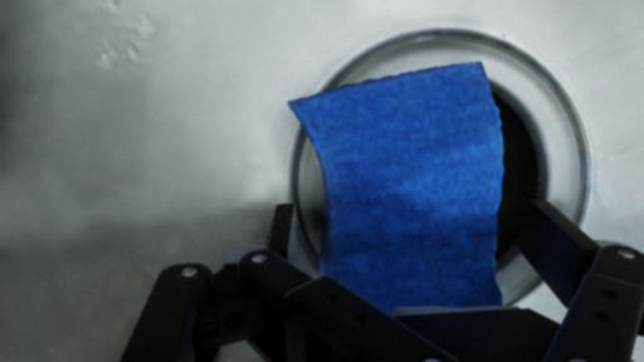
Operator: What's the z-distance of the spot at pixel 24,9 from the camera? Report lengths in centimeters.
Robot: Roughly 15.1 cm
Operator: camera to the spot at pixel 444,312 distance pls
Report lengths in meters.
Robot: Roughly 0.099 m
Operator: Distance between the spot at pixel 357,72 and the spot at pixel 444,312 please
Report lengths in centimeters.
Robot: Roughly 10.0 cm
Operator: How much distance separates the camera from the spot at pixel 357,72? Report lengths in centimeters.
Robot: Roughly 16.6 cm
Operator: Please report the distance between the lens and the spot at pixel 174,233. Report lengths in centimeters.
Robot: Roughly 16.8 cm
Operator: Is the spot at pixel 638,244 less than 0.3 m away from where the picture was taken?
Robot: Yes
